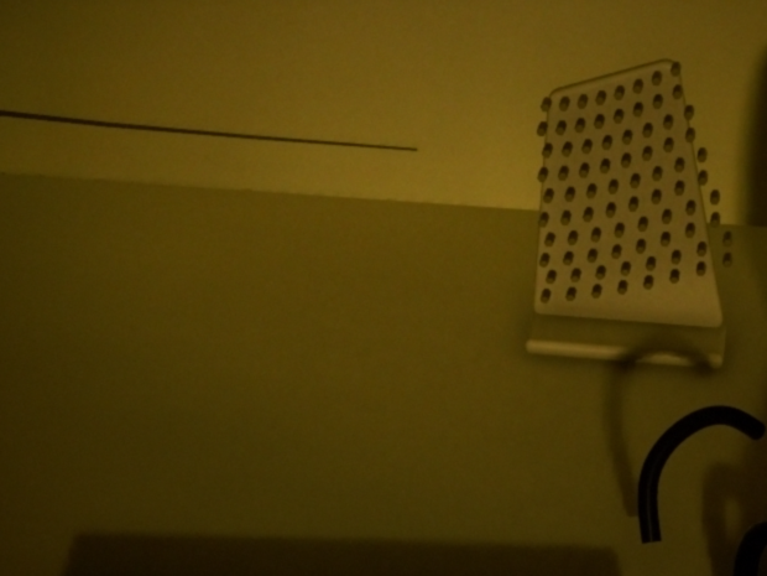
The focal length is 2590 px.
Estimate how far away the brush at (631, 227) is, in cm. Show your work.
True size ≈ 8.4 cm
Opposite edges: (623, 361), (641, 64)
Size in the image = √((641 - 623)² + (361 - 64)²) = 298 px
Distance = focal length × true size / size in the image = 2590 × 8.4 / 298 = 73.0 cm
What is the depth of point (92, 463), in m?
0.67
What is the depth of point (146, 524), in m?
0.64
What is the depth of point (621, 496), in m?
0.66
